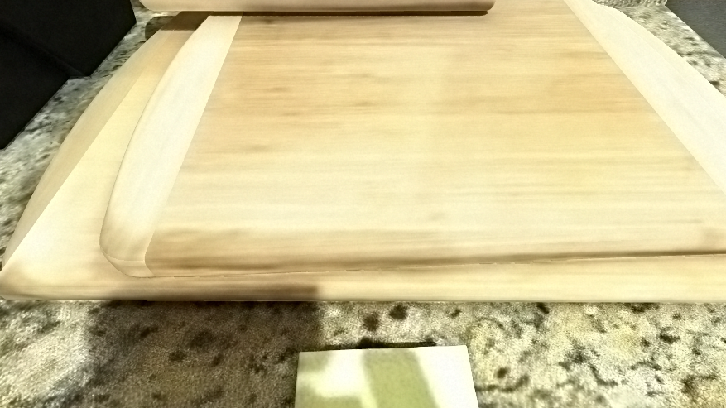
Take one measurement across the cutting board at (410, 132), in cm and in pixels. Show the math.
Actual span ≈ 35.2 cm
Endpoints: (128, 144), (720, 119)
Span in pixels = √((720 - 128)² + (144 - 119)²) = 593 px
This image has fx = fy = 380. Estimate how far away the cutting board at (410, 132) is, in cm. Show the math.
Distance = focal length × actual span / span in pixels = 380 × 35.2 / 593 = 22.6 cm
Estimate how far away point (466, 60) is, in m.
0.278
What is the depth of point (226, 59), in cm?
28.0
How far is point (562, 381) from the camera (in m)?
0.169
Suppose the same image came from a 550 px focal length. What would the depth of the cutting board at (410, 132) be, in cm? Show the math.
Distance = focal length × actual span / span in pixels = 550 × 35.2 / 593 = 32.6 cm
